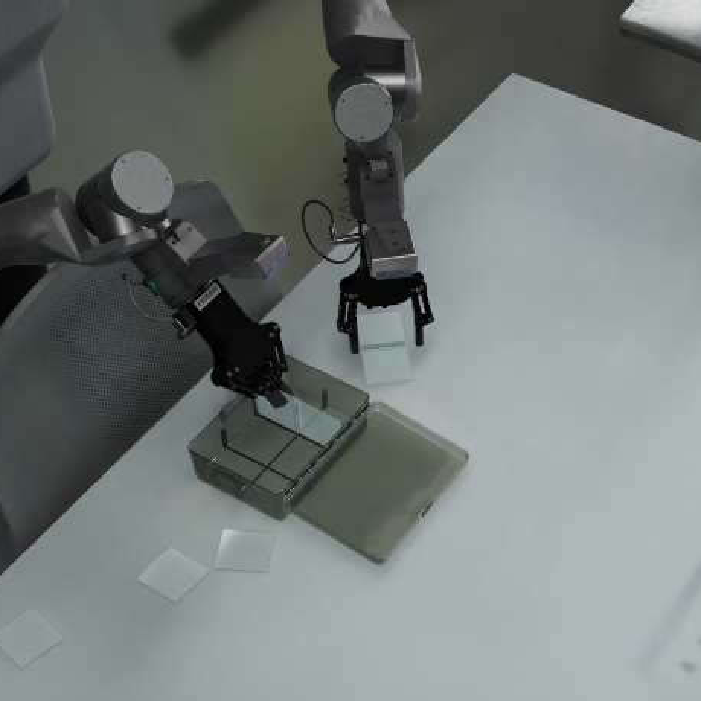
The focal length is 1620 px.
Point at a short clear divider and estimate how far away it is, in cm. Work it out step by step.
Position in the image: (232, 552)
Endpoints: (217, 548), (269, 553)
Span in pixels = √((269 - 217)² + (553 - 548)²) = 52 px
Actual span ≈ 5.1 cm
Distance = focal length · actual span / span in pixels = 1620 · 5.1 / 52 = 158.9 cm
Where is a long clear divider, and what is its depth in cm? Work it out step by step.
Position in the image: (387, 363)
Endpoints: (361, 351), (406, 343)
Span in pixels = √((406 - 361)² + (351 - 343)²) = 46 px
Actual span ≈ 5.1 cm
Distance = focal length · actual span / span in pixels = 1620 · 5.1 / 46 = 179.6 cm
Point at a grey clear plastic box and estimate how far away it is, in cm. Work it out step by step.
Position in the image: (343, 488)
Endpoints: (222, 405), (426, 511)
Span in pixels = √((426 - 222)² + (511 - 405)²) = 230 px
Actual span ≈ 24.1 cm
Distance = focal length · actual span / span in pixels = 1620 · 24.1 / 230 = 169.7 cm
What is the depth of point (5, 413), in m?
1.58
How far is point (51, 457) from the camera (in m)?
1.64
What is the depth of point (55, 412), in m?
1.65
